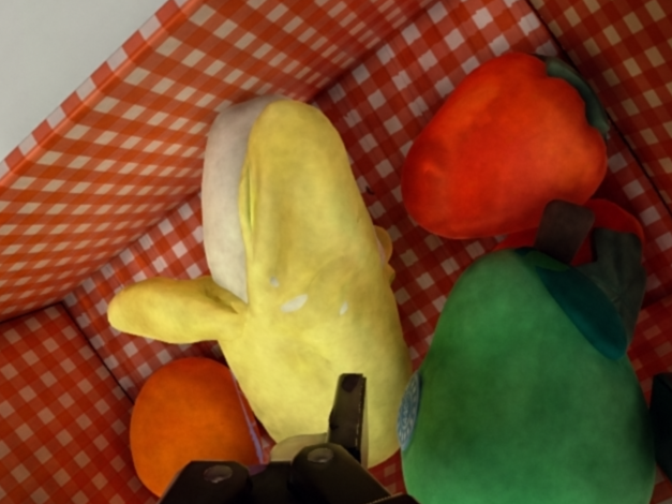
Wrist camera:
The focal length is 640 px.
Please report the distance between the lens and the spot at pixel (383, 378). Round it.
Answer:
19 cm.
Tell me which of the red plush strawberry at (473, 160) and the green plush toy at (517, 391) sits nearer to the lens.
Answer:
The green plush toy.
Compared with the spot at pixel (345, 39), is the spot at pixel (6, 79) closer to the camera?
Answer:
No.
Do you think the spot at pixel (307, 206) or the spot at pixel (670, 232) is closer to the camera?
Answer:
The spot at pixel (307, 206).
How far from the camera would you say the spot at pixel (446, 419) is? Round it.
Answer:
15 cm.
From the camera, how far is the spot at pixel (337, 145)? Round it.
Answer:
16 cm.
